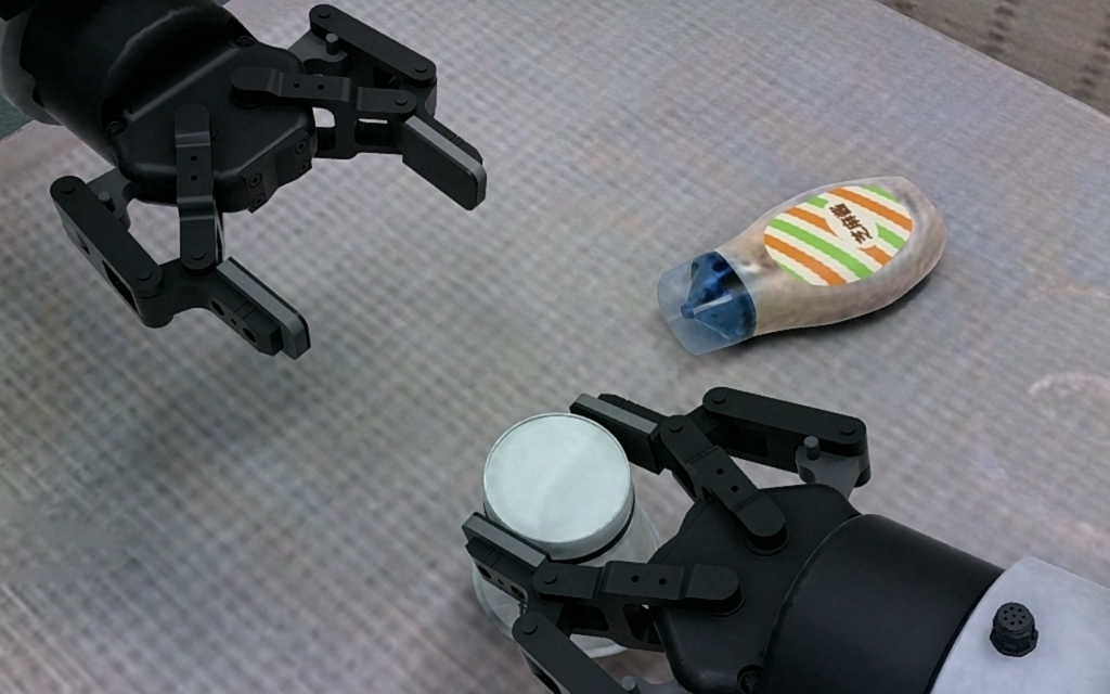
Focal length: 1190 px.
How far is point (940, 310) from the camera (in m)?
0.602
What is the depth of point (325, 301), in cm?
61.0
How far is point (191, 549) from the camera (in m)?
0.528
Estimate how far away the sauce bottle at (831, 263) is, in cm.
62.2
